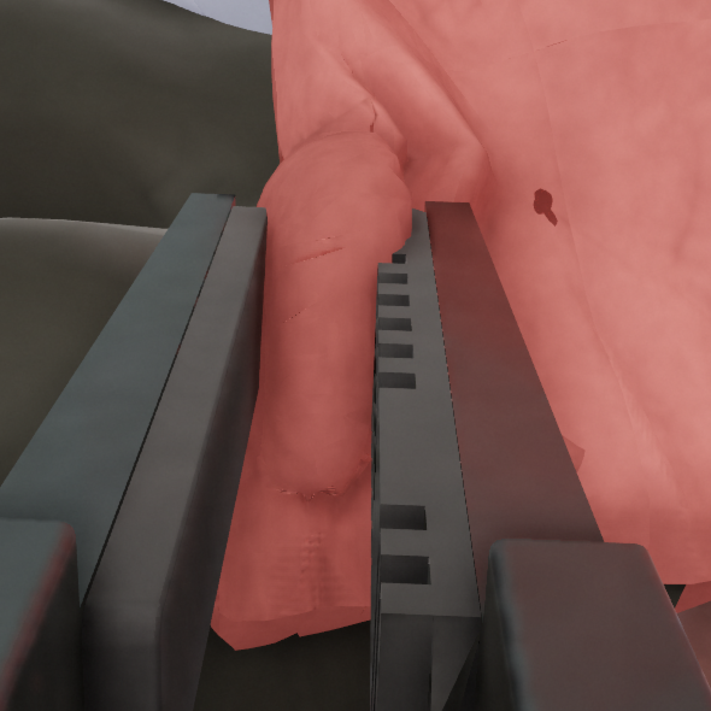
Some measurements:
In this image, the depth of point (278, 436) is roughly 8.8 cm.
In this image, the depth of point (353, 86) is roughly 10.1 cm.
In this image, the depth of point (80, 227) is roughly 12.6 cm.
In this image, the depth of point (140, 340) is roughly 7.0 cm.
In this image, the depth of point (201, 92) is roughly 17.3 cm.
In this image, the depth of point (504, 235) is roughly 10.9 cm.
